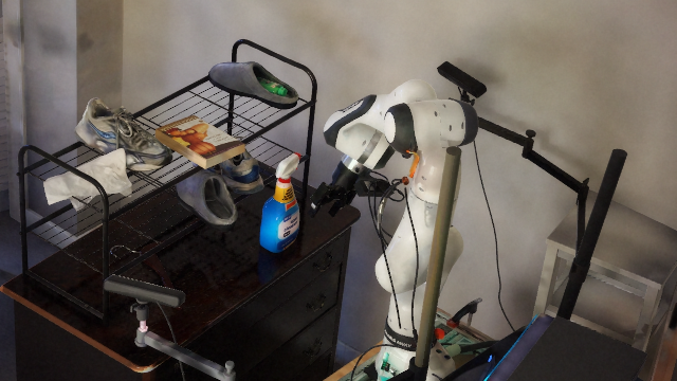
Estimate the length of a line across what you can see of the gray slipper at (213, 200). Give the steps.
Actual size ≈ 10.9 cm
Edges: (191, 212), (229, 193)
Size in the image = √((229 - 191)² + (212 - 193)²) = 42 px
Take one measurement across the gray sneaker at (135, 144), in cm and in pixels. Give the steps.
Actual size ≈ 24.9 cm
Edges: (83, 113), (167, 163)
Size in the image = √((167 - 83)² + (163 - 113)²) = 98 px
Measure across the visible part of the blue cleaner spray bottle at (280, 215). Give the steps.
Actual size ≈ 10.3 cm
Edges: (262, 214), (299, 218)
Size in the image = √((299 - 262)² + (218 - 214)²) = 37 px
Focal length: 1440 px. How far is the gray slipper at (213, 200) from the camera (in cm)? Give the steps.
Distance = focal length · actual size / size in the image = 1440 · 10.9 / 42 = 373.7 cm
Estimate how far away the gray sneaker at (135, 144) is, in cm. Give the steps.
Distance = focal length · actual size / size in the image = 1440 · 24.9 / 98 = 365.9 cm
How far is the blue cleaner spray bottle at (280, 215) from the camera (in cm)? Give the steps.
Distance = focal length · actual size / size in the image = 1440 · 10.3 / 37 = 400.9 cm
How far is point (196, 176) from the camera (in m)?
3.736
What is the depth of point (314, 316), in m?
4.094
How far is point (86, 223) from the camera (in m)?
5.026
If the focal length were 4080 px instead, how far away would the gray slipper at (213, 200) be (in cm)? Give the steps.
Distance = focal length · actual size / size in the image = 4080 · 10.9 / 42 = 1058.9 cm
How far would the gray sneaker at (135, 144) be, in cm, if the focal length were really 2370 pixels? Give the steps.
Distance = focal length · actual size / size in the image = 2370 · 24.9 / 98 = 602.2 cm
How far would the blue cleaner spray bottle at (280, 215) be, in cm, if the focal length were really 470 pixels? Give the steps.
Distance = focal length · actual size / size in the image = 470 · 10.3 / 37 = 130.8 cm
